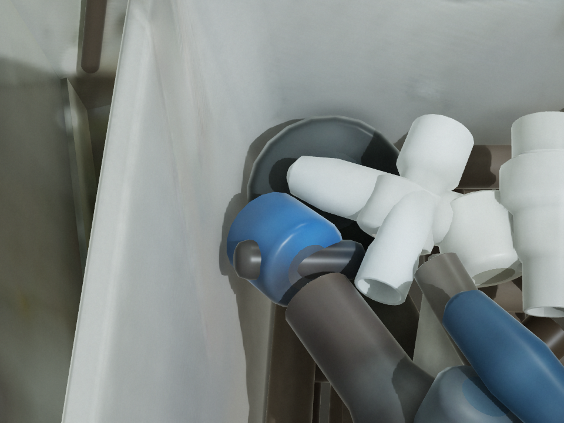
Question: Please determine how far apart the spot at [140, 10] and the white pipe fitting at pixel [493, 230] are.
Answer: 15.3 cm

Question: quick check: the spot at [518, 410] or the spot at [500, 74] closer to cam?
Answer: the spot at [518, 410]

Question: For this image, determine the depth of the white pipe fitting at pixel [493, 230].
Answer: 33.1 cm

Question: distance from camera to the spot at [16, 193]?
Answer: 75.5 cm

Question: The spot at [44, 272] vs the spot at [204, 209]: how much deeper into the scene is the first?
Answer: 44.8 cm

